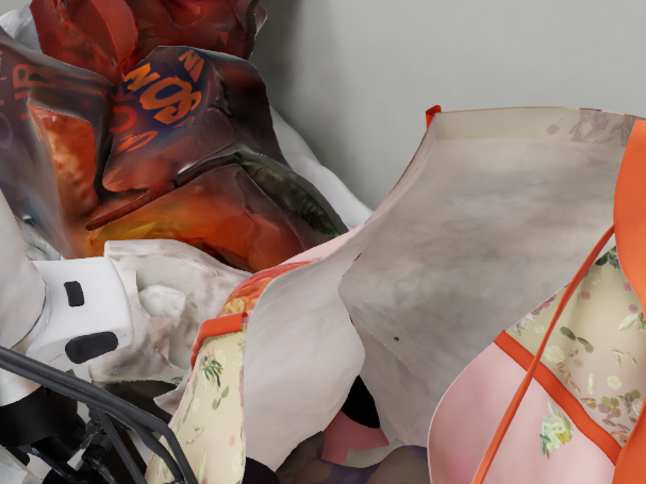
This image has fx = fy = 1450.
Query: Along the viewing direction, how far away is pixel column 63, row 37 in cm? Return JSON.
Result: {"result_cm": 120.7}
Query: Compute the depth of pixel column 624, row 219 in camera coordinates. Measure in cm. Return JSON.
Result: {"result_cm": 83.6}
Query: distance from camera to pixel column 324, row 466 in cm? Return JSON.
Result: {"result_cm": 87.4}
